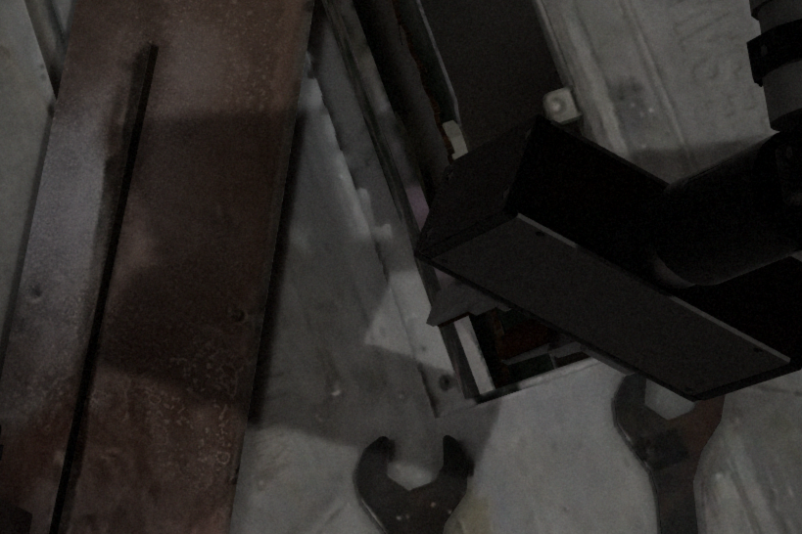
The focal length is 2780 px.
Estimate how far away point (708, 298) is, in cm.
108.8
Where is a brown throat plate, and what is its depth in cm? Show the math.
Position in the image: (194, 151)
Edge pixels: (34, 213), (274, 251)
Size in the image = √((274 - 34)² + (251 - 213)²) = 243 px
Actual size ≈ 12.0 cm
Distance = focal length × actual size / size in the image = 2780 × 12.0 / 243 = 137.3 cm
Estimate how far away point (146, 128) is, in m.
1.38
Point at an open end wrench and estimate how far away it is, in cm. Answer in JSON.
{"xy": [667, 440], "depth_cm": 133.4}
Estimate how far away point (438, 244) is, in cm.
110.8
